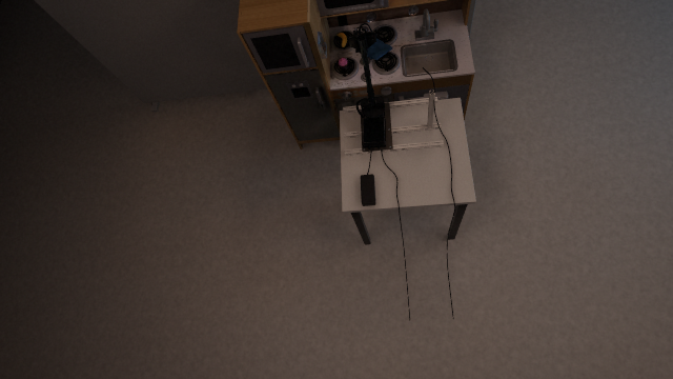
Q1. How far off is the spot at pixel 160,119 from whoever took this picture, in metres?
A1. I'd estimate 2.93 m.

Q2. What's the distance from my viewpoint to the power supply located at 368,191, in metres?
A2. It's 1.72 m away.

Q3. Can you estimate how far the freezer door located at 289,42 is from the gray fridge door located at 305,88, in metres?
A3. Around 0.40 m, point to point.

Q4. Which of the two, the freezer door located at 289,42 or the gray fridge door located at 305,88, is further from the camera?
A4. The gray fridge door is farther.

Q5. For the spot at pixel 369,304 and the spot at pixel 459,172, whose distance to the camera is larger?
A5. The spot at pixel 369,304 is the more distant one.

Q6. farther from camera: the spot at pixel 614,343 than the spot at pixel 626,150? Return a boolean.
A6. false

